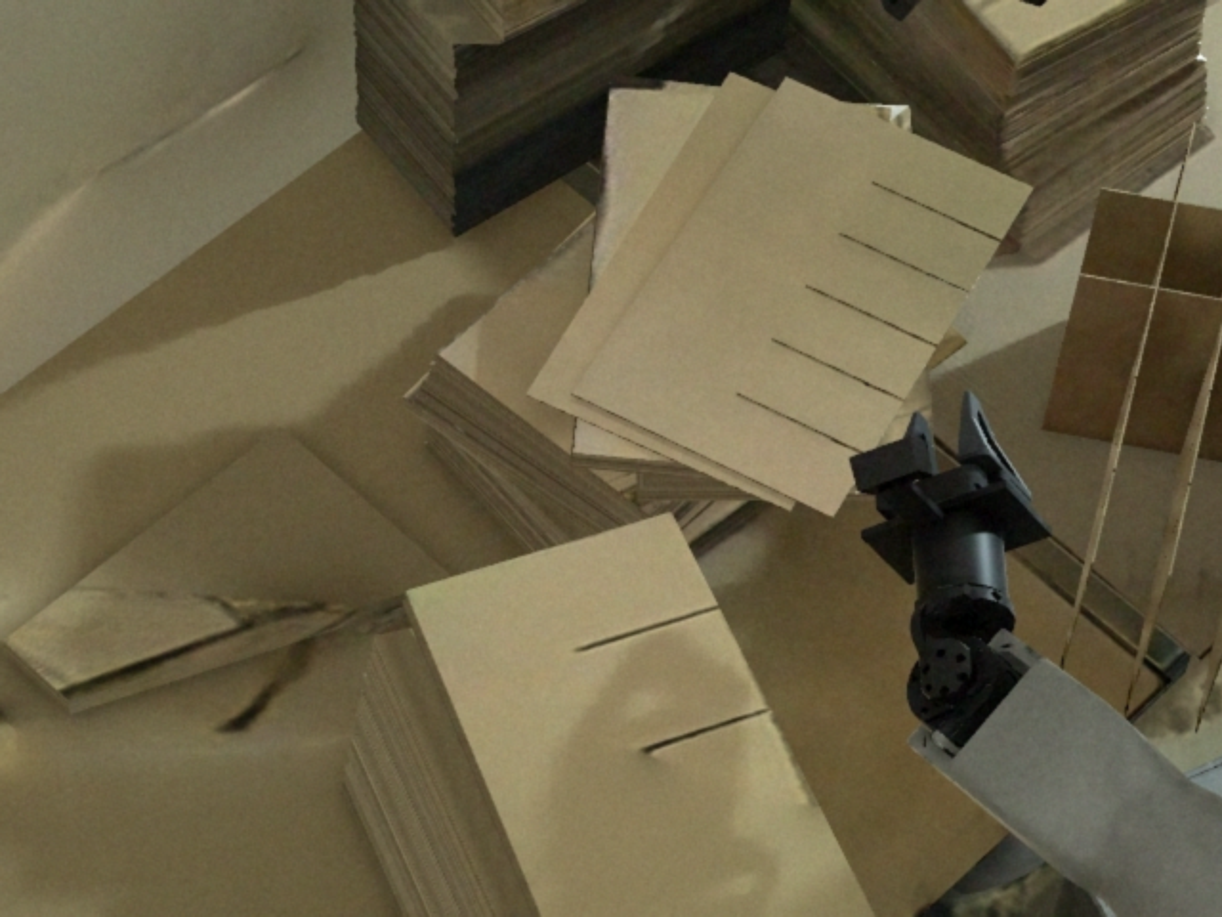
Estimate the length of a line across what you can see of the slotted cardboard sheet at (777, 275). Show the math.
True size ≈ 20.0 cm
Edge pixels: (688, 221), (925, 366)
Apparent size = √((925 − 688)² + (366 − 221)²) = 278 px
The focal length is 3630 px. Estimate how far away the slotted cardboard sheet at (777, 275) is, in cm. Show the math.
Distance from the camera = focal length × true size ÷ apparent size = 3630 × 20.0 ÷ 278 = 261.2 cm
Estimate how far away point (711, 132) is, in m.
2.59
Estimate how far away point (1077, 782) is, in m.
2.09
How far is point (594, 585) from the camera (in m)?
2.38
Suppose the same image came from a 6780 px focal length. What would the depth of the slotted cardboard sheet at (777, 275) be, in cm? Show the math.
Distance from the camera = focal length × true size ÷ apparent size = 6780 × 20.0 ÷ 278 = 487.8 cm
